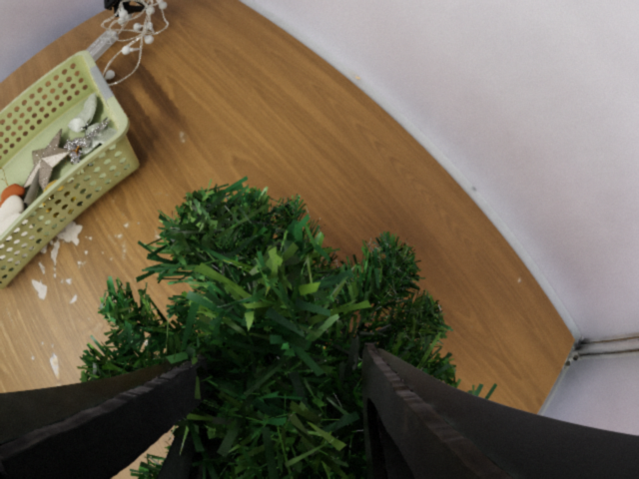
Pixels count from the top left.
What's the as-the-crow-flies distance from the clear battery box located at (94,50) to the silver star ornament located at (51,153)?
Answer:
~22 cm
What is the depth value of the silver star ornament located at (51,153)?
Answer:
~30 cm
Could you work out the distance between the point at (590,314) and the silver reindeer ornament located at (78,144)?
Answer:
~82 cm
